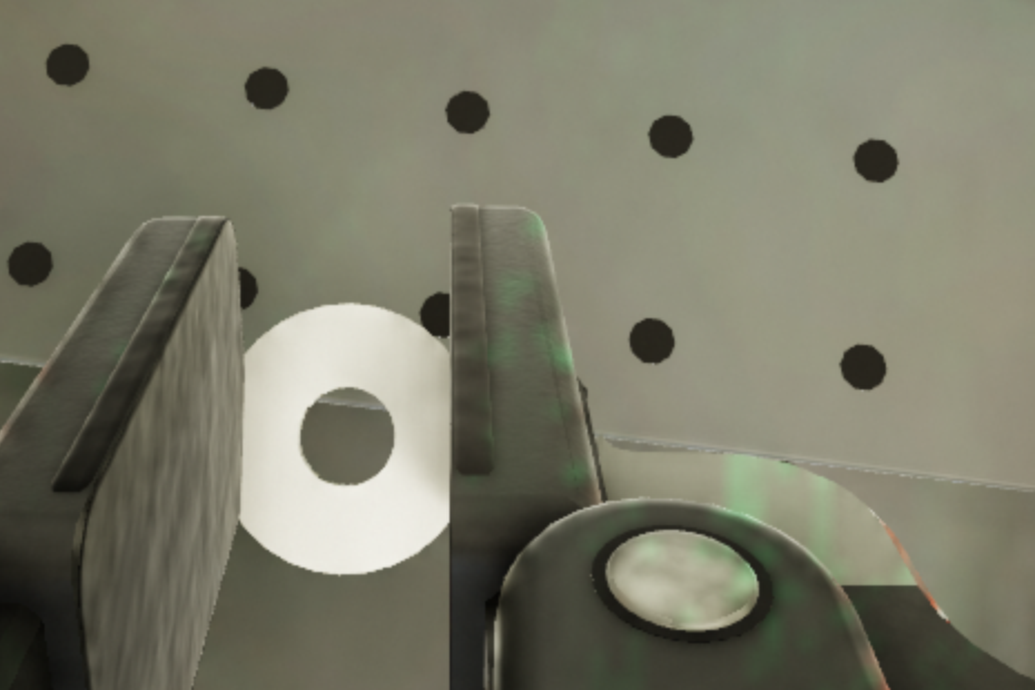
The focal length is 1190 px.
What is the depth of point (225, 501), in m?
0.079
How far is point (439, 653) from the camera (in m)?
0.145
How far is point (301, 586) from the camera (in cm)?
14.7
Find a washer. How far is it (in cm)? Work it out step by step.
Position in the image: (321, 510)
Opposite edges: (345, 304), (345, 574)
Size in the image = 574 - 304 = 270 px
Actual size ≈ 1.9 cm
Depth = focal length · actual size / size in the image = 1190 · 1.9 / 270 = 8.4 cm
